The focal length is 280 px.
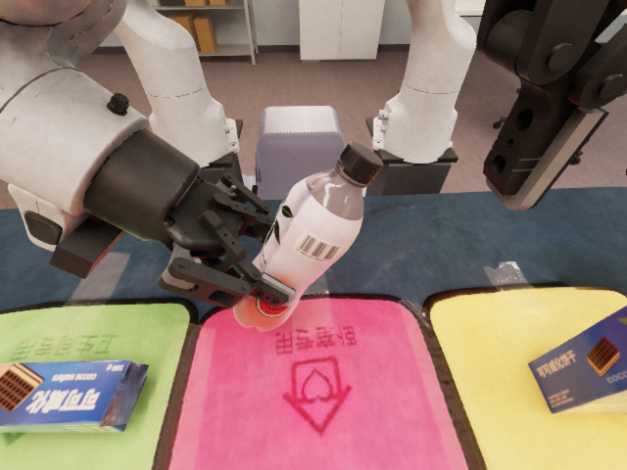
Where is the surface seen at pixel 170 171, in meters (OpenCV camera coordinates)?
(-0.100, -0.044, 0.194)

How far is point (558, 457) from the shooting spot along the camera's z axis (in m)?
0.269

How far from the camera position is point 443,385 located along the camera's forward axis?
311 mm

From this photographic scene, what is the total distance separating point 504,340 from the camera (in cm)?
34.6

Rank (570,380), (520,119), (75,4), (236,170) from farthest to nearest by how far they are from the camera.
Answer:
1. (236,170)
2. (570,380)
3. (75,4)
4. (520,119)

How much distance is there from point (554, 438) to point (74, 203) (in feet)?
1.537

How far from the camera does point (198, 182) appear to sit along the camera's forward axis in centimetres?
24.3

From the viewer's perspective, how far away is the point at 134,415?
0.290 meters

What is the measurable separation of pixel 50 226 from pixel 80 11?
14.3 centimetres

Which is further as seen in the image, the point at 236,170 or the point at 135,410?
the point at 236,170

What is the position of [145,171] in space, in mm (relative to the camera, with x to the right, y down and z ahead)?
(-112, -42, 184)

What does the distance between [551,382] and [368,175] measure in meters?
0.309

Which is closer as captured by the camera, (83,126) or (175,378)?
(83,126)

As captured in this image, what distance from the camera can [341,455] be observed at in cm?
26.9

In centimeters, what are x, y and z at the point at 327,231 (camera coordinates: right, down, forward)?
(1.0, -0.3, 20.2)

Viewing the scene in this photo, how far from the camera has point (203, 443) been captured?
0.901 ft

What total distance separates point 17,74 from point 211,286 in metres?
0.159

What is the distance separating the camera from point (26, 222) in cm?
19.9

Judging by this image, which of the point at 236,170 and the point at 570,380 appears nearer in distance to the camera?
the point at 570,380

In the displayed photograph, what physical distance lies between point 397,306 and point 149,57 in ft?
1.790

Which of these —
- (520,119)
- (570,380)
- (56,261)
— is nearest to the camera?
(520,119)

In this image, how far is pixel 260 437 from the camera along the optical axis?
10.95 inches

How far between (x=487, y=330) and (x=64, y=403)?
465 millimetres
